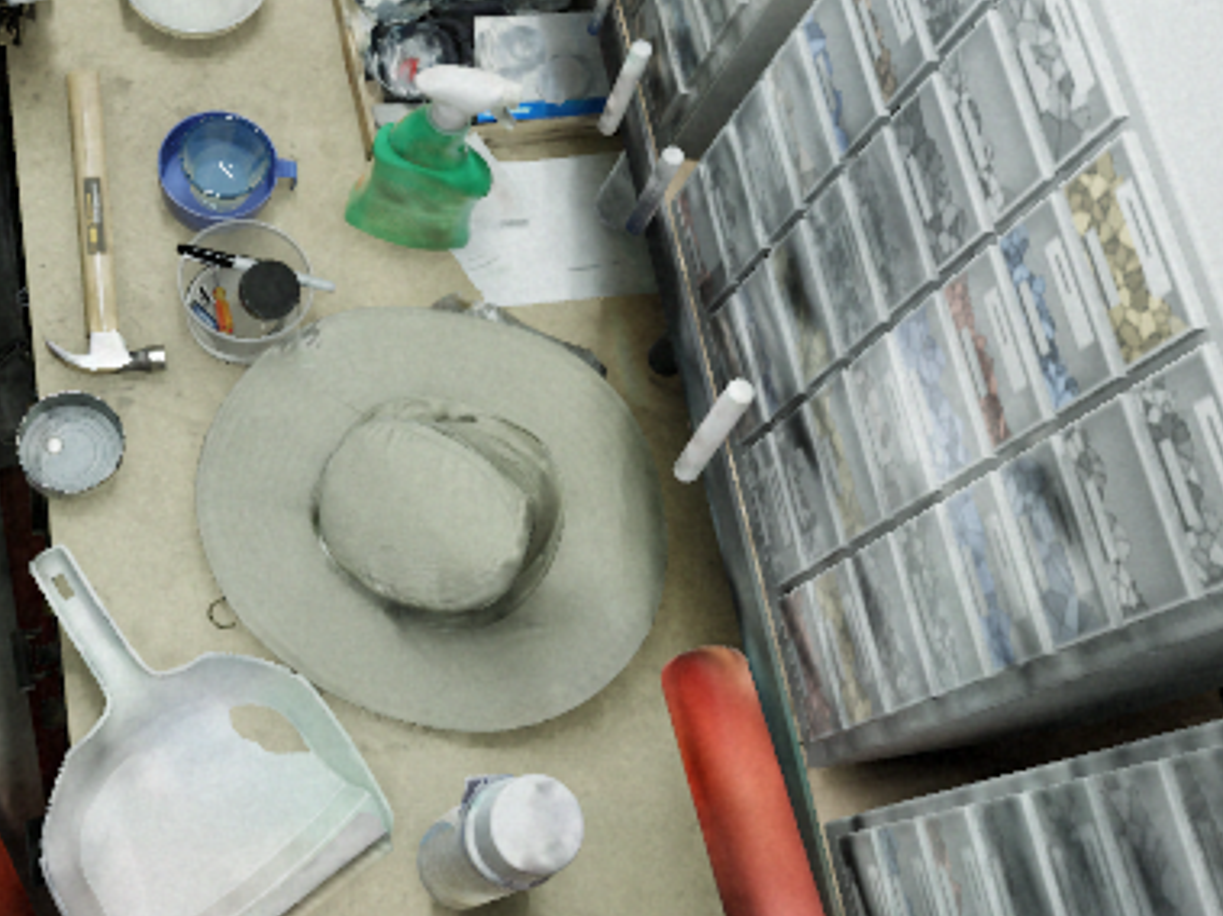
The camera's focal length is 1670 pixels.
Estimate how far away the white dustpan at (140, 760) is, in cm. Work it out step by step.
Real size ~ 21.0 cm
Edge pixels: (45, 818), (290, 671)
Size in pixels = sqrt((290 - 45)**2 + (818 - 671)**2) = 286 px
Depth = focal length * real size / size in pixels = 1670 * 21.0 / 286 = 122.6 cm
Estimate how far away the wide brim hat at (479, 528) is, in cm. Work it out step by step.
Real size ~ 39.0 cm
Edge pixels: (197, 458), (664, 575)
Size in pixels = sqrt((664 - 197)**2 + (575 - 458)**2) = 481 px
Depth = focal length * real size / size in pixels = 1670 * 39.0 / 481 = 135.4 cm
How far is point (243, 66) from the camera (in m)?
1.58
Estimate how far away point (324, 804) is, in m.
1.30
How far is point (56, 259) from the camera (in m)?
1.46
